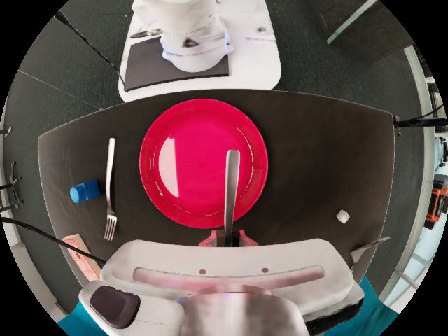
- Is the small blue block located at (83,194) positioned less than 6 inches from the arm's fingertips?
= No
- Must the jaws be moved left so they line up with the silver fork located at (108,175)?
= Yes
- In the gripper's own coordinates, how far up or down is the silver fork located at (108,175) from its approach axis in inches? Number only. Use signs: + is down.
= -2.4
- Give me the range from the camera to the silver fork located at (108,175). Use inches. Number only.
= 9.0
